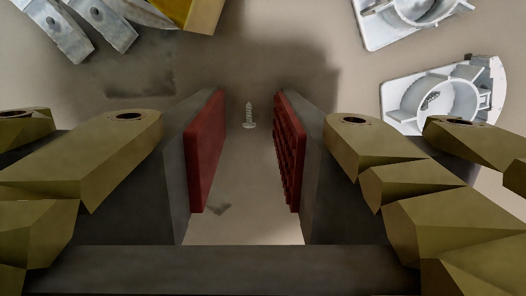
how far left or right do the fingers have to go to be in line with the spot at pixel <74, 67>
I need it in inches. left 2.8 inches
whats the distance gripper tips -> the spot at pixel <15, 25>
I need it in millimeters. ~96 millimeters
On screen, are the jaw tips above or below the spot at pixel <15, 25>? below
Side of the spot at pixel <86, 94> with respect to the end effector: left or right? left
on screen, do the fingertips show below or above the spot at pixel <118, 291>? above
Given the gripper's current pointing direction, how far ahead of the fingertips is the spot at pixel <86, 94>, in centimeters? ~0.5 centimeters
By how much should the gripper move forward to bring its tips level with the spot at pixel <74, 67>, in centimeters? ~0.5 centimeters
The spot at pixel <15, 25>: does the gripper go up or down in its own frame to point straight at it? up
